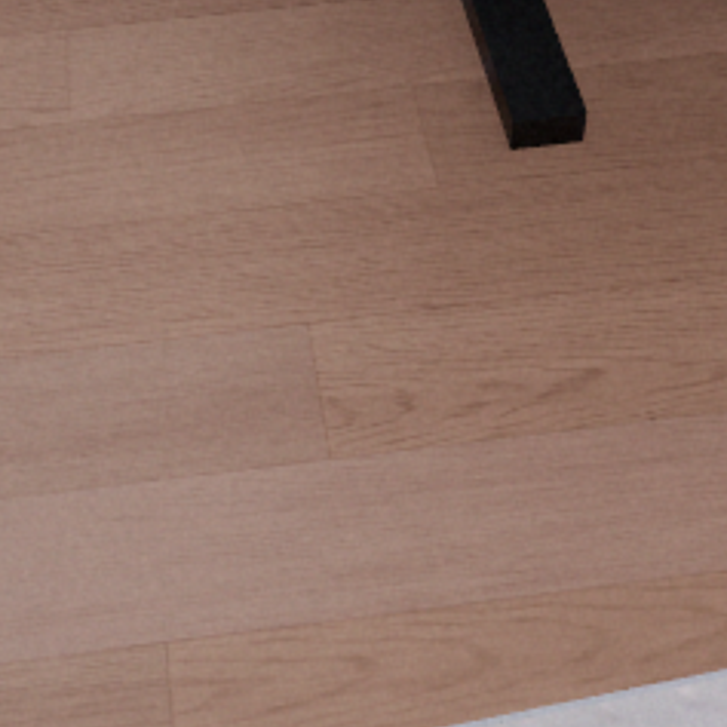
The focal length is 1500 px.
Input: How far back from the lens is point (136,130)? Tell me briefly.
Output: Relative to the camera, point (136,130) sits at a depth of 1430 mm.
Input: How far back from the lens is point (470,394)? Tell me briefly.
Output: Relative to the camera, point (470,394) sits at a depth of 1213 mm.
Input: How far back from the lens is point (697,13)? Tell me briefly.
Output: Relative to the camera, point (697,13) sits at a depth of 1536 mm.
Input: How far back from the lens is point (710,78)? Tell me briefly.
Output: Relative to the camera, point (710,78) sits at a depth of 1470 mm.
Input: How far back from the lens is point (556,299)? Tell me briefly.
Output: Relative to the camera, point (556,299) sits at a depth of 1281 mm.
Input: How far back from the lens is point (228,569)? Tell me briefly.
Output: Relative to the camera, point (228,569) sits at a depth of 1105 mm.
